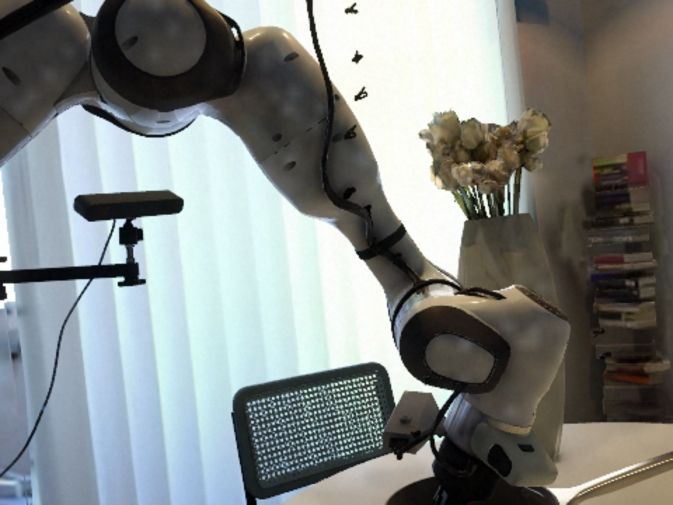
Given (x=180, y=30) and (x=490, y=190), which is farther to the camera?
(x=490, y=190)

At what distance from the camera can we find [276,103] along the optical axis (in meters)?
0.58

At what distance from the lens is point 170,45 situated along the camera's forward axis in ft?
1.63

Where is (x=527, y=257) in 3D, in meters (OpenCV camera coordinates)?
(0.340, 0.009, 1.121)

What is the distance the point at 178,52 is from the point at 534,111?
0.78m

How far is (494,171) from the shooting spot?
1096 mm

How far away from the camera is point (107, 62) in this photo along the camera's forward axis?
0.50m

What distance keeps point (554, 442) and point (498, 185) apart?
472mm

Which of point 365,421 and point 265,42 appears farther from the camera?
point 365,421

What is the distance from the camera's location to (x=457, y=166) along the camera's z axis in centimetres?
109.4

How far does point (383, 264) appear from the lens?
29.18 inches

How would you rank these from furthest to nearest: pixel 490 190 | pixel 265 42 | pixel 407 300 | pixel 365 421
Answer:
pixel 365 421 > pixel 490 190 > pixel 407 300 > pixel 265 42

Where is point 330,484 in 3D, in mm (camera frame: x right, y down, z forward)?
(-11, 418, 1150)

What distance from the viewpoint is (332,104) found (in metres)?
0.57

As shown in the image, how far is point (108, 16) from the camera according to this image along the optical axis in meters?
0.49

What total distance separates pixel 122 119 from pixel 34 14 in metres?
0.23

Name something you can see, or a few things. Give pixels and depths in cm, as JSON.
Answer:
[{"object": "cream flowers", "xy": [502, 147], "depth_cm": 113.2}]

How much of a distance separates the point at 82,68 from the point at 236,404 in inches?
44.29
